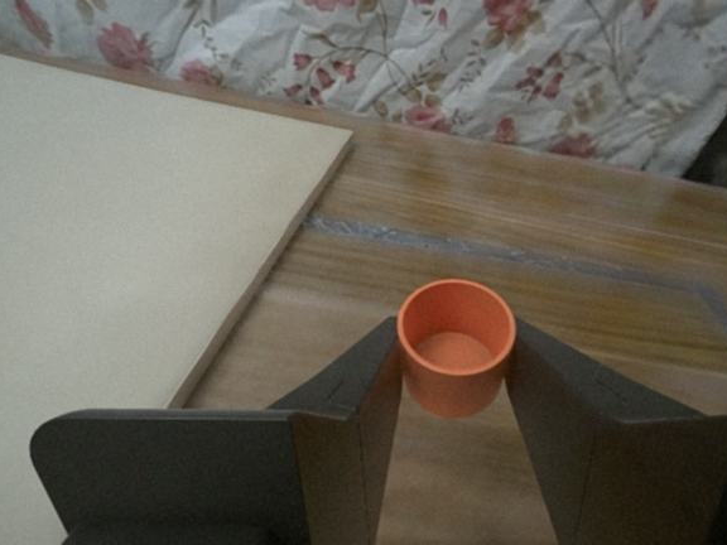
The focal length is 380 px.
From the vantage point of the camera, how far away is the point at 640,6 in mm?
402

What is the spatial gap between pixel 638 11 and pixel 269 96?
44.8cm

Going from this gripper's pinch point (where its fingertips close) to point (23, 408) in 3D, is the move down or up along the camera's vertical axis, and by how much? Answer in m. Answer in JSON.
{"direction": "down", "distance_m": 0.035}

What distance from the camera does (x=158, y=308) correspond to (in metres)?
0.21

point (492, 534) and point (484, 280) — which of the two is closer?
point (492, 534)

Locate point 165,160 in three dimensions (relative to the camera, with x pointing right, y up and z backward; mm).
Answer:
(-155, 89, -324)

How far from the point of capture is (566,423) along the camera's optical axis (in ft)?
0.22

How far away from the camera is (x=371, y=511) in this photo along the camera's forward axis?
2.86 inches

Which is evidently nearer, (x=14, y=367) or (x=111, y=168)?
(x=14, y=367)

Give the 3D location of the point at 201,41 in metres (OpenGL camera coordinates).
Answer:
(-0.193, 0.281, -0.488)

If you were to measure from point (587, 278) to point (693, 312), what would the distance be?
0.08 m

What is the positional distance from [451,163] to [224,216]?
0.26 meters

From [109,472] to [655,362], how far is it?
0.922ft

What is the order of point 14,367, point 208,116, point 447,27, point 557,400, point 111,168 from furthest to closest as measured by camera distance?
point 447,27, point 208,116, point 111,168, point 14,367, point 557,400

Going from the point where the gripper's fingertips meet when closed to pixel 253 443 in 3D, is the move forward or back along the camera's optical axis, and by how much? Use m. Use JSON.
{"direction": "back", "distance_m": 0.070}

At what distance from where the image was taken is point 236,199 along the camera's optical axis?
0.29 metres

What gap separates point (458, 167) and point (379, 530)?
1.176 ft

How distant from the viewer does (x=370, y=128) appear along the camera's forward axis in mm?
472

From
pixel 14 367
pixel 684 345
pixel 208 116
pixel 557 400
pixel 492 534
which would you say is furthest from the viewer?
pixel 208 116

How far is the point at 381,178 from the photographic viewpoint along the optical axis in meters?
0.37

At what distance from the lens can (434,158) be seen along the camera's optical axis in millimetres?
426

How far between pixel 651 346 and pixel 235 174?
32.8cm

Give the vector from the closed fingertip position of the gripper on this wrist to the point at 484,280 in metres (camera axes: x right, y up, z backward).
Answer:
(0.064, 0.012, -0.160)

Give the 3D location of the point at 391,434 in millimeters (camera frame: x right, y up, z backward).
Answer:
(7, -38, -89)

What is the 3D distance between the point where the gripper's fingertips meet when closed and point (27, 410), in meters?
0.16

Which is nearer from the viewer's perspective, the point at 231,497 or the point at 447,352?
the point at 231,497

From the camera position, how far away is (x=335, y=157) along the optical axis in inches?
14.30
